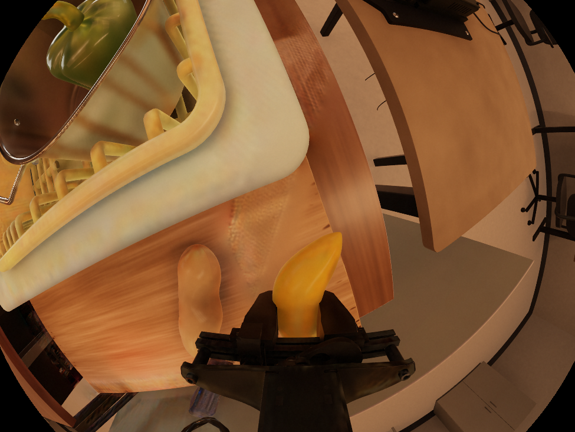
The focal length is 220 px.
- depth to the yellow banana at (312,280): 11 centimeters
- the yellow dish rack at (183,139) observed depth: 6 centimeters
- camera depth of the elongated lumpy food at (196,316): 13 centimeters
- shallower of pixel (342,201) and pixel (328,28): pixel (342,201)
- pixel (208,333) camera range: 10 centimeters
